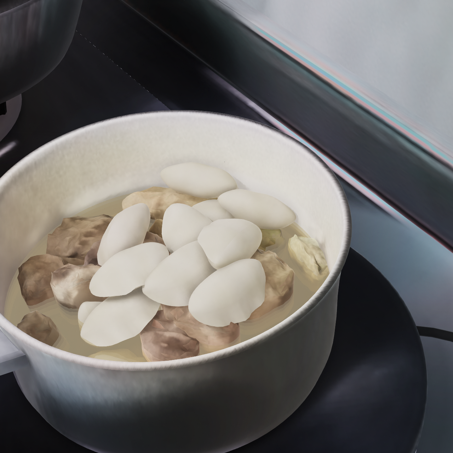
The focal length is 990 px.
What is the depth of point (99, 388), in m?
0.440
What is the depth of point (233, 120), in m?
0.552
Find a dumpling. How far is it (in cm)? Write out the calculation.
Pixel: (214, 300)
Edge pixels: (217, 270), (240, 321)
Size in pixels = √((240 − 217)² + (321 − 270)²) = 56 px
True size ≈ 2.8 cm
Distance = focal length × true size ÷ size in pixels = 990 × 2.8 ÷ 56 = 49.5 cm
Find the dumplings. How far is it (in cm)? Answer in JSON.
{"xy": [225, 243], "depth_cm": 49.9}
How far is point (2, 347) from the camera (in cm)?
45.2
